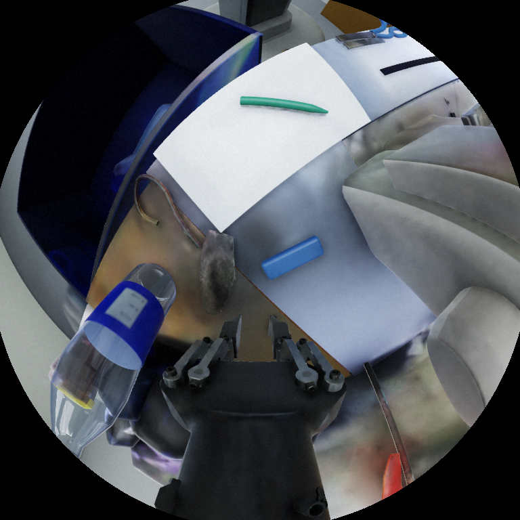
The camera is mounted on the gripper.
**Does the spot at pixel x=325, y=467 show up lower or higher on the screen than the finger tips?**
In the photo, the spot at pixel x=325, y=467 appears lower than the finger tips.

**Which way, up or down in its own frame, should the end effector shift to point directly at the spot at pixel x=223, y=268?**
In gripper coordinates, pointing straight at the spot at pixel x=223, y=268 requires the gripper to move up.

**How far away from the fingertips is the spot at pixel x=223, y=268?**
About 0.063 meters.

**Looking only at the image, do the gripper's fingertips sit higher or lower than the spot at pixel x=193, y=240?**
The gripper's fingertips are lower in the image.

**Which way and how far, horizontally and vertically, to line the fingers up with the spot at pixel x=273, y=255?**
Correction is 0.019 meters to the right and 0.062 meters up.

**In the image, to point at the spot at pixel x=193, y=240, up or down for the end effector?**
In the picture, up.

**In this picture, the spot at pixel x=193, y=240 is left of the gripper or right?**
Left, I think.

